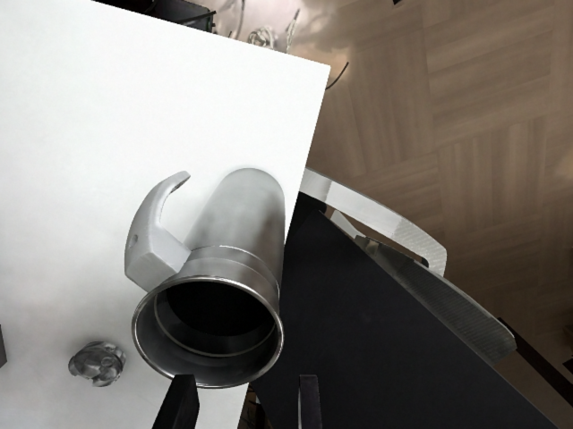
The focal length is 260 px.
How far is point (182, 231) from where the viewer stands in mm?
371

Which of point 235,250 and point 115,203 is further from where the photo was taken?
point 115,203

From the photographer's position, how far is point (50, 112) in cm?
30.7

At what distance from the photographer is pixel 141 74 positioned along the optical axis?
0.295m

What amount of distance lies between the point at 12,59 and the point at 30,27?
4.2 cm

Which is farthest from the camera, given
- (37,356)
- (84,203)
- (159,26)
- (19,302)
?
(37,356)

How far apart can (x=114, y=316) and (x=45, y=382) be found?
0.738 feet

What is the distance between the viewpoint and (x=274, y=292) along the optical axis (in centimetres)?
15.8

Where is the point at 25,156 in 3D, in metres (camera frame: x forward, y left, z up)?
(0.326, 0.328, 0.073)

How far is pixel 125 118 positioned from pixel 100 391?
1.682 feet

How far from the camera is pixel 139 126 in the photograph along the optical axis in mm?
316

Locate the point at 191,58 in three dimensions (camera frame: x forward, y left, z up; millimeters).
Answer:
(290, 107, 175)

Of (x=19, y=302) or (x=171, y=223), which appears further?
(x=19, y=302)

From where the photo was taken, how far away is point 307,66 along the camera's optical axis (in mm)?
297

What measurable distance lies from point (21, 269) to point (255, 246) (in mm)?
436

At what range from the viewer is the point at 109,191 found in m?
0.346

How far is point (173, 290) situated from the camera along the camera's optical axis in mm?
190

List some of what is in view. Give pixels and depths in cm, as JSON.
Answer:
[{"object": "steel jug", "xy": [219, 334], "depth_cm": 19.3}]
